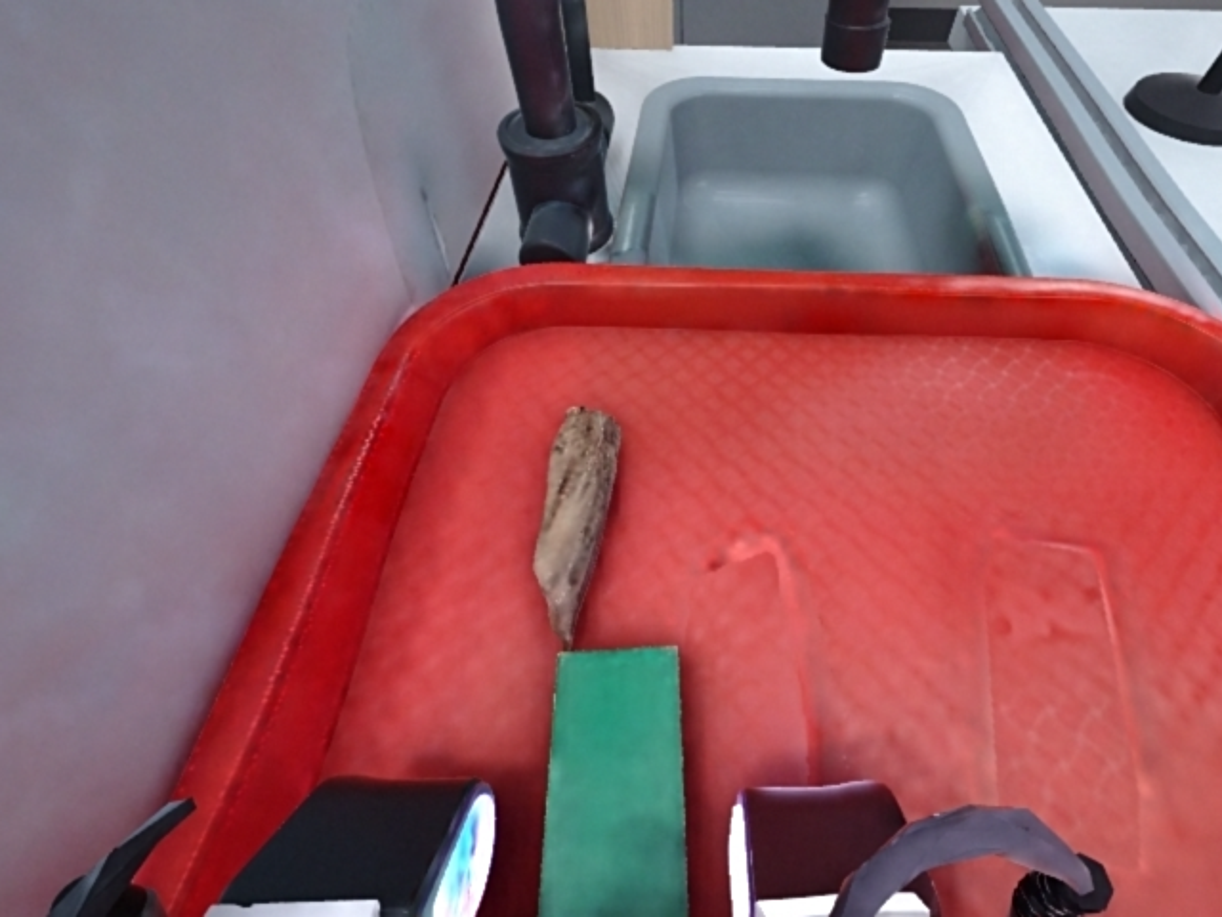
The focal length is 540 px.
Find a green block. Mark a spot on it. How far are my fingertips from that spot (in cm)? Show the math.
Where the fingertips would meet: at (616, 798), depth ≈ 11.0 cm
Green block: at (636, 854), depth ≈ 10.8 cm
Forward = object depth − fingertip depth = 10.8 − 11.0 = -0.2 cm
Right of the fingertips ≈ 0.4 cm
Down from the fingertips ≈ 1.0 cm
Total distance = √(forward² + right² + down²) = √((-0.2)² + 0.4² + 1.0²) = 1.1 cm
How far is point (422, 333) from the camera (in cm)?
18.5
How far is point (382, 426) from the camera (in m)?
0.166
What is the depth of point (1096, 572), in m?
0.154
